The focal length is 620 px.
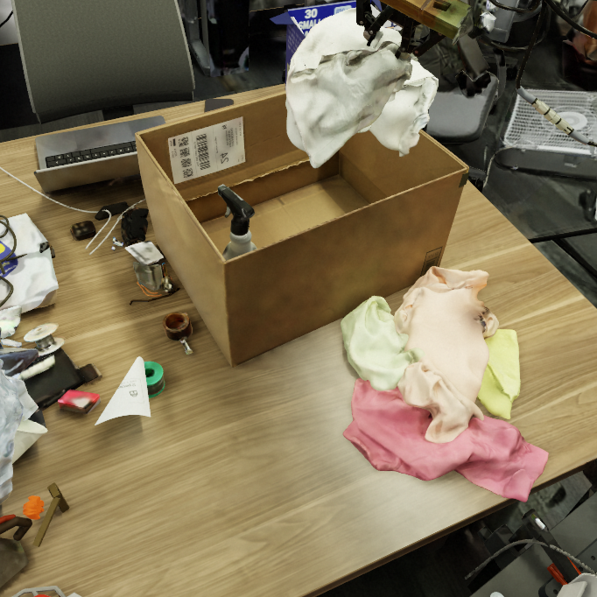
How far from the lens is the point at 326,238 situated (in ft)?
3.210

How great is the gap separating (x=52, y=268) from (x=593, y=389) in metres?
0.996

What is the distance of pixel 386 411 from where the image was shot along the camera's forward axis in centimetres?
100.6

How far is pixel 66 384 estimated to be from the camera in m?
1.034

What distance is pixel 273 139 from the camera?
1246 millimetres

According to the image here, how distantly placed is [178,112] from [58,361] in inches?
31.46

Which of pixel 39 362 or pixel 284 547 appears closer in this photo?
pixel 284 547

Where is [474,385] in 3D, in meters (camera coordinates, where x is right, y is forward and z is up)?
(0.282, 1.010, -0.140)

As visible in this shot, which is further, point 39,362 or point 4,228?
point 4,228

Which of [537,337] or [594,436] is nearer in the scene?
[594,436]

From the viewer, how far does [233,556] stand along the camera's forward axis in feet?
2.868

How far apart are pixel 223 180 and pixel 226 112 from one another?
0.487 ft

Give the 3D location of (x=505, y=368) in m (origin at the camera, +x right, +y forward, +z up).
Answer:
(0.361, 1.095, -0.121)

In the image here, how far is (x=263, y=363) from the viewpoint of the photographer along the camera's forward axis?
1091mm

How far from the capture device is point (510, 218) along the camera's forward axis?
2418mm

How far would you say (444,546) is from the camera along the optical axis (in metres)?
1.580

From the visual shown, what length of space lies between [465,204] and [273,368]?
0.617 meters
